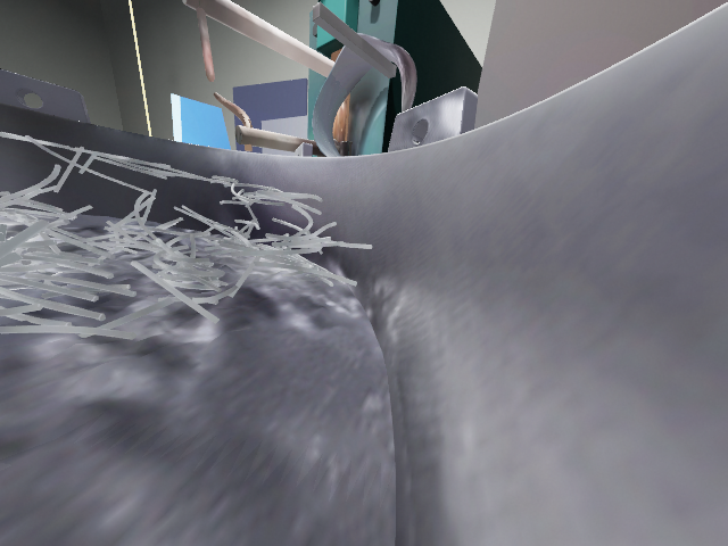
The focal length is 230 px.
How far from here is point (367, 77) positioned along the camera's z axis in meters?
0.640

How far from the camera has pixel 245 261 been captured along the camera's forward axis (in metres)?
0.154

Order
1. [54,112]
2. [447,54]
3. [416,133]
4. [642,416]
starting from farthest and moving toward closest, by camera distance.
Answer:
[447,54] → [54,112] → [416,133] → [642,416]

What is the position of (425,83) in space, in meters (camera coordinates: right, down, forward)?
(0.187, -0.572, 0.710)

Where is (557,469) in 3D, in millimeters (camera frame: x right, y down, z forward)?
(22, 23, 27)

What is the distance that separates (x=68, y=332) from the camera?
6.2cm

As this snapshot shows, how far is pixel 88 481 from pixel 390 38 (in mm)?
825

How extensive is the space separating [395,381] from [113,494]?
0.199 ft

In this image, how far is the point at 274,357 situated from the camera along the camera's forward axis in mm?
68

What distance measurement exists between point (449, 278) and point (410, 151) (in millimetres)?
88

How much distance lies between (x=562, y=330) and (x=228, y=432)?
6.3 centimetres

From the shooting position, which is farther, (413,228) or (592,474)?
(413,228)

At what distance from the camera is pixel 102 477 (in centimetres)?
3.8

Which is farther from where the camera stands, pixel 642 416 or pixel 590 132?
pixel 590 132

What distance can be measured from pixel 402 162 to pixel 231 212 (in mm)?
148

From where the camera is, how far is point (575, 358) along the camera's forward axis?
31mm

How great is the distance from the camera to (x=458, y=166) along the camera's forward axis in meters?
0.092

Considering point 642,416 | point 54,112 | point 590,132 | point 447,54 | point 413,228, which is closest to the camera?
point 642,416

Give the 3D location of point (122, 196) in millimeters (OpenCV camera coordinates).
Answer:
(-192, -61, 186)

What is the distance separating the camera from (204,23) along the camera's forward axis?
17.73 inches

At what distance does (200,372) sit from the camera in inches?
2.35

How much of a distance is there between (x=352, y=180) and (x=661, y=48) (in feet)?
0.435

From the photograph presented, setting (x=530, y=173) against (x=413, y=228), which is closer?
(x=530, y=173)
